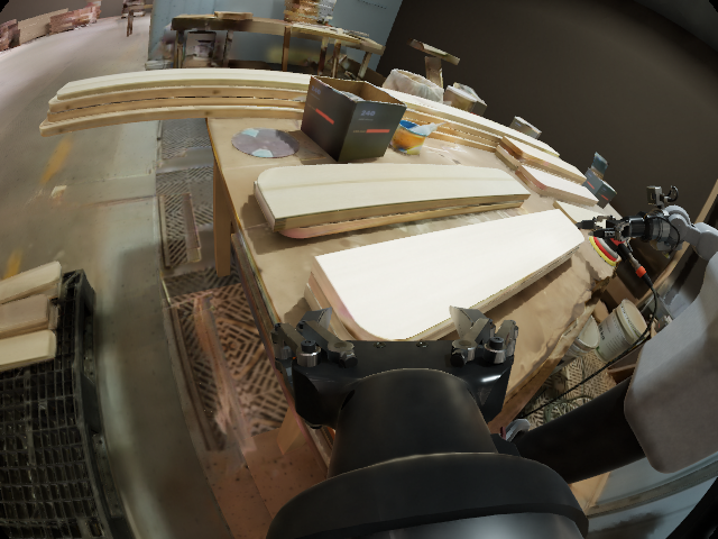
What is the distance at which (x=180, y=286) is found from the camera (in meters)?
1.05

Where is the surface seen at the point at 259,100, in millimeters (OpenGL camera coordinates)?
(-201, 341, -527)

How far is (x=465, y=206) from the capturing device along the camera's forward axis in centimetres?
49.9

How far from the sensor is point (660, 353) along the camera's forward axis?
9.35 inches

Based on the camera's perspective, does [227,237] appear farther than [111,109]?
Yes

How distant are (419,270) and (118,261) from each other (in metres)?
1.32

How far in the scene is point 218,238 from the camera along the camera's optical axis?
0.99 m

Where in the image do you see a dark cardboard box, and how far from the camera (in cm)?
[381, 116], 47.2 cm

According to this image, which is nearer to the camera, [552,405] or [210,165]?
[552,405]

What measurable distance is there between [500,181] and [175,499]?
1206mm

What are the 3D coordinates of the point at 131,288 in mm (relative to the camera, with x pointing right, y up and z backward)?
(-906, -74, -977)

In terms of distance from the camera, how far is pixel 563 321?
406 mm

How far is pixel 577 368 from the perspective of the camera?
1421 mm

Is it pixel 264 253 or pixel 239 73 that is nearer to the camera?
pixel 264 253

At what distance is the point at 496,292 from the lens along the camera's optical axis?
0.30 m

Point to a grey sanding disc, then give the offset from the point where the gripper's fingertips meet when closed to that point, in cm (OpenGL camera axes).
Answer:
(260,144), offset (-19.0, 24.0, -23.2)

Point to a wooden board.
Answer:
(380, 189)

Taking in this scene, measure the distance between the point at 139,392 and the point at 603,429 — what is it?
116.8 cm

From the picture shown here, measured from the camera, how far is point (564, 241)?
0.47 metres
